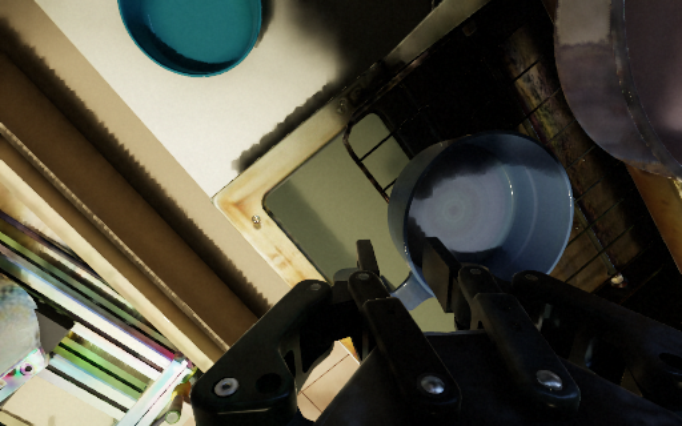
I need to know which of pixel (601, 37) and pixel (124, 96) is farther from the camera.
A) pixel (124, 96) B) pixel (601, 37)
A
I'm trying to tell which is farther from the camera, pixel (354, 89) or pixel (501, 300).
A) pixel (354, 89) B) pixel (501, 300)
A
Next, the distance between pixel (354, 89) and pixel (96, 31).
A) 10 inches B) 14 inches
A
Camera distance of pixel (295, 8)?
A) 13 inches B) 25 inches
A
Pixel (124, 96) and pixel (601, 37): distance?
A) 15 inches B) 28 inches
A
Guess how far pixel (497, 117) is from the lens.
A) 4 inches B) 13 inches C) 7 inches
B
